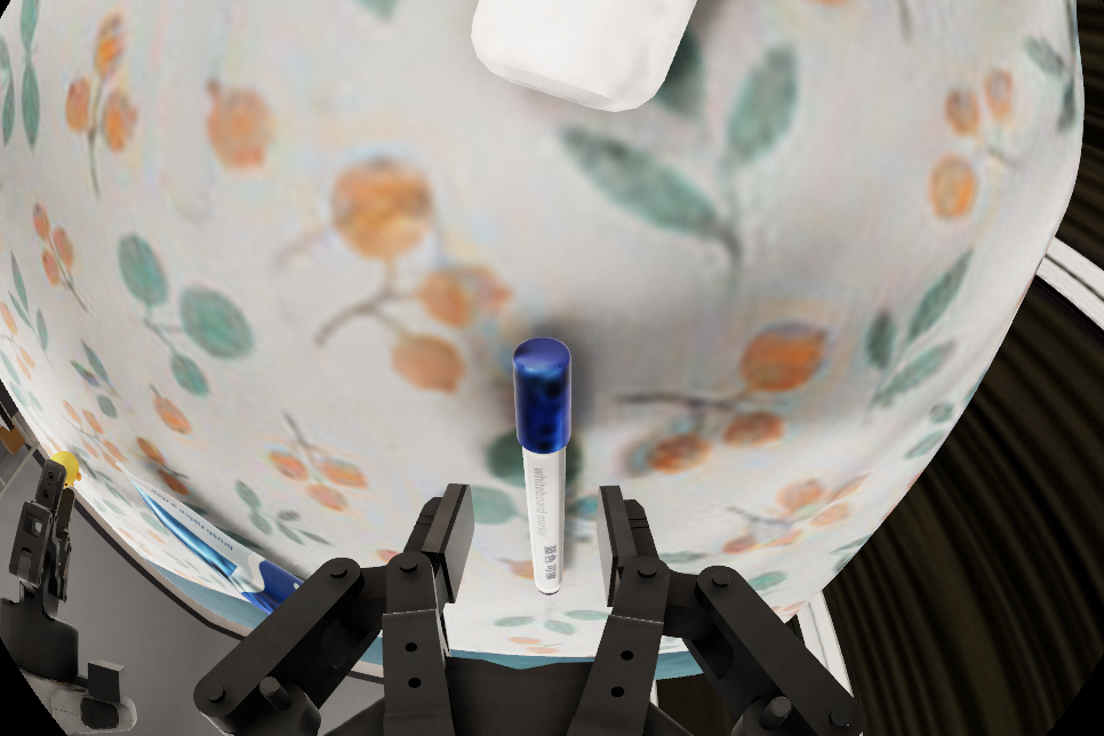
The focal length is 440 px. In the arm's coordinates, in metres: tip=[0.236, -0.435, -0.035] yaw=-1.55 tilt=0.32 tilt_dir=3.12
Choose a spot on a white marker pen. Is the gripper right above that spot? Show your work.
White marker pen: at (551, 548)
Spot straight below the gripper: (534, 503)
Error right in the image ≈ 0.005 m
Error up in the image ≈ -0.032 m
Image right, in the arm's axes = (cos(yaw), sin(yaw)) = (cos(-1.55), sin(-1.55)) = (0.021, -1.000)
Image up, in the arm's axes = (-sin(yaw), cos(yaw)) = (1.000, 0.021)
Move = error right * image right + error up * image up = 0.005 * (0.021, -1.000) + (-0.032) * (1.000, 0.021) = (-0.032, -0.006) m
New position = tip + move = (0.236, -0.435) + (-0.032, -0.006) = (0.204, -0.441) m
Distance to move = sqrt((-0.032)^2 + (-0.006)^2) = 0.033 m
Lined up (within 0.02 m)? 0.033 >= 0.02, so no
